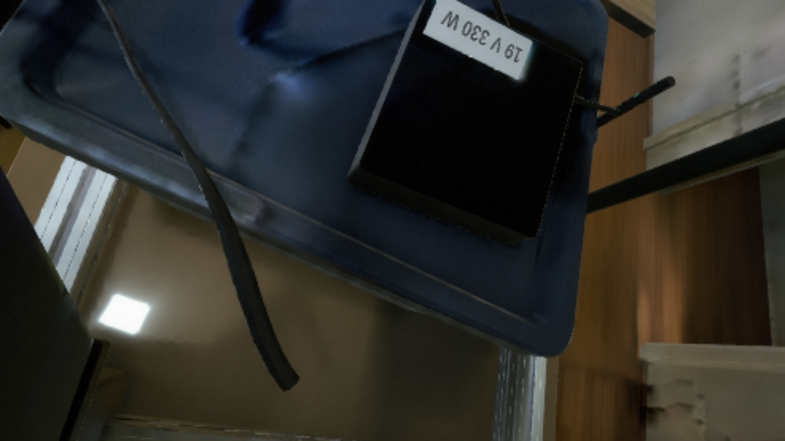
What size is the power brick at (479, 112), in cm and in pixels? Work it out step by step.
Real span ≈ 13.5 cm
Endpoints: (437, 217), (514, 29)
Span in pixels = √((514 − 437)² + (217 − 29)²) = 203 px
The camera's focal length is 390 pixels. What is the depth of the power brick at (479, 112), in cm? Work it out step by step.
Depth = focal length × real span ÷ span in pixels = 390 × 13.5 ÷ 203 = 25.9 cm
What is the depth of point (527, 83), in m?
0.259
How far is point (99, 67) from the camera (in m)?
0.208
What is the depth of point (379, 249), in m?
0.245
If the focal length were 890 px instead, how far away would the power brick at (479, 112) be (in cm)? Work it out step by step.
Depth = focal length × real span ÷ span in pixels = 890 × 13.5 ÷ 203 = 59.2 cm
